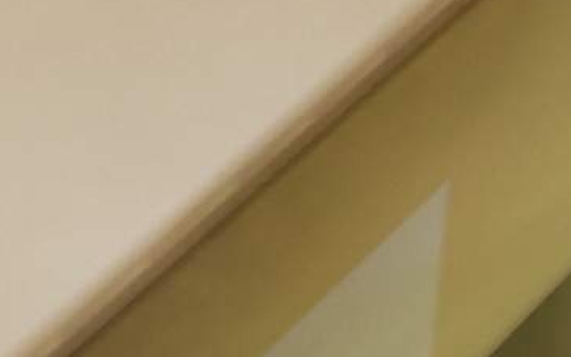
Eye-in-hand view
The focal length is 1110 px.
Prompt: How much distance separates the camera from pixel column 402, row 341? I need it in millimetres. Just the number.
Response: 157

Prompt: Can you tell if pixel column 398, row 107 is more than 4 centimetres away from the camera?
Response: Yes

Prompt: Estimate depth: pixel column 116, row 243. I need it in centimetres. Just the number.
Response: 8.2

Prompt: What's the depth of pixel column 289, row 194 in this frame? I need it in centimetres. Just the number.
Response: 9.0

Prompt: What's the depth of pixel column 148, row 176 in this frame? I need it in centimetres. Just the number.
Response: 8.4

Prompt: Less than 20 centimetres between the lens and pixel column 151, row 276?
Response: Yes

